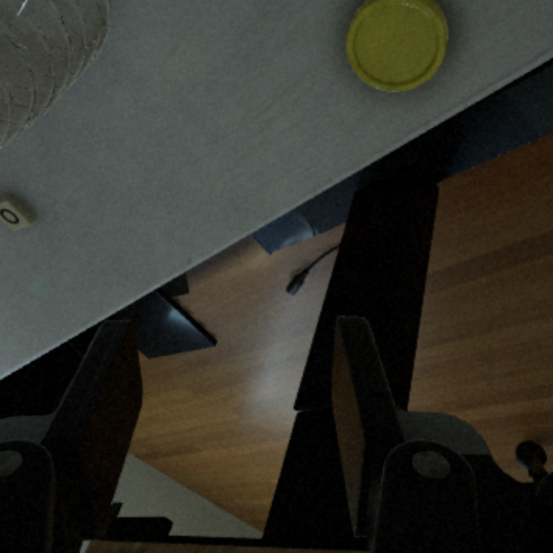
**How far does the hand need to go straight ahead to be even with the yellow disc seen at <392, 49> (centimetres)?**
9.7

**How far does the hand need to go straight ahead to be even with the spot at pixel <224, 146> (centimetres)?**
14.1

**How far does the hand need to go straight ahead to be even with the spot at pixel <331, 136> (centimetres)?**
12.3

